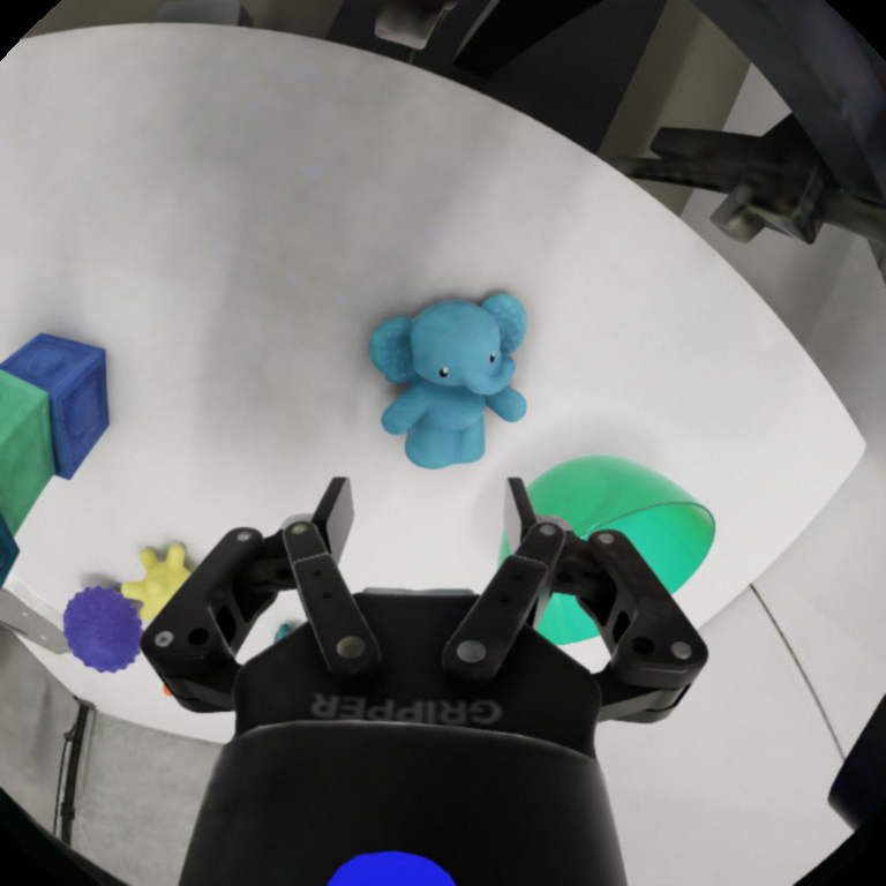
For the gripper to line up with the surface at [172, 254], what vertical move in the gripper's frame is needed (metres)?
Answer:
up by 0.112 meters
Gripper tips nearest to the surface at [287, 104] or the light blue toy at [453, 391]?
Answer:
the light blue toy at [453, 391]
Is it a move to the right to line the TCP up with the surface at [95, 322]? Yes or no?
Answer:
no
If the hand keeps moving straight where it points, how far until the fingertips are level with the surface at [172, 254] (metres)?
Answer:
approximately 0.016 meters
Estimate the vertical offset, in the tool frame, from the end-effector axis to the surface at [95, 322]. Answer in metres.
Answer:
up by 0.087 meters
